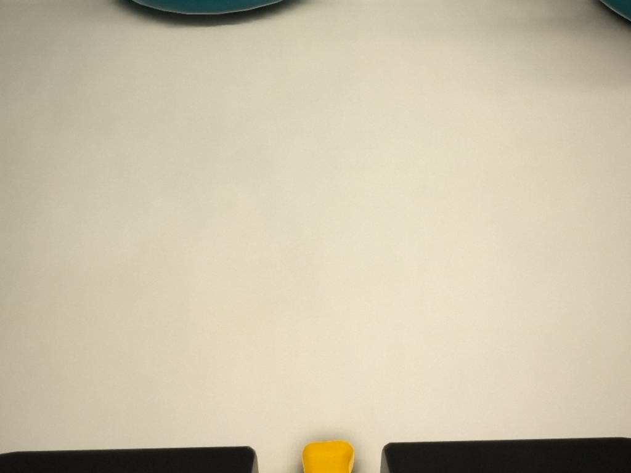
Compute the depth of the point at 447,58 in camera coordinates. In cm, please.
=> approximately 26.9 centimeters
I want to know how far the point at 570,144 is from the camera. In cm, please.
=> approximately 24.5 centimeters
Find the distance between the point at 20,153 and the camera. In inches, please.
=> approximately 9.6 inches
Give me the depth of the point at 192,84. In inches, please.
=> approximately 10.3 inches
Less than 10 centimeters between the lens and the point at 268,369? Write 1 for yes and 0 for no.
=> 0
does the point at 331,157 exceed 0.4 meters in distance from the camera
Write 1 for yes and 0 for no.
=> 0
